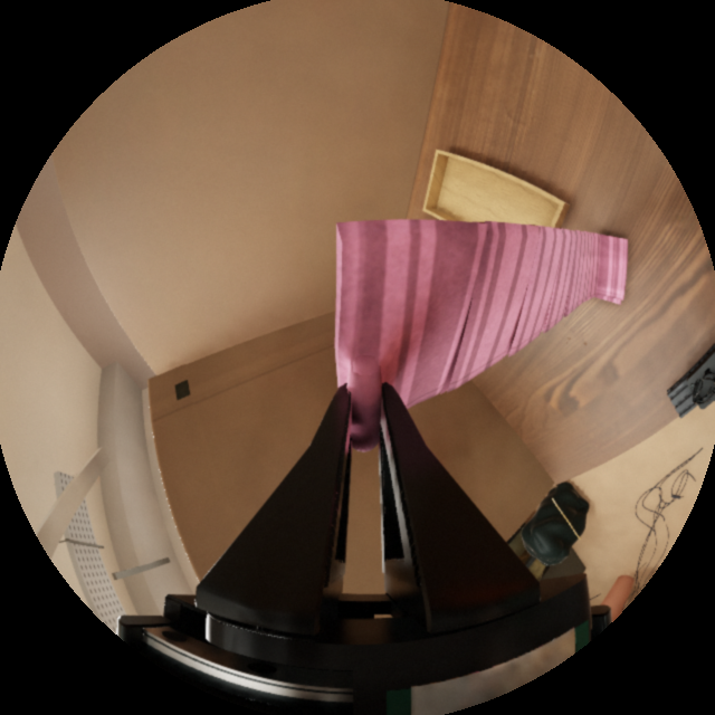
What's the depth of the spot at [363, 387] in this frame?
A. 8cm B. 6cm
A
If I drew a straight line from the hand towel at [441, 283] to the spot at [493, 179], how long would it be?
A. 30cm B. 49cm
B
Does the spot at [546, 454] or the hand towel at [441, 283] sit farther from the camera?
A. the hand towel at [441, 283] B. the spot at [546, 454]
B
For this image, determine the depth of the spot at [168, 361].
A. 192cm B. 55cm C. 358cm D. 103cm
B
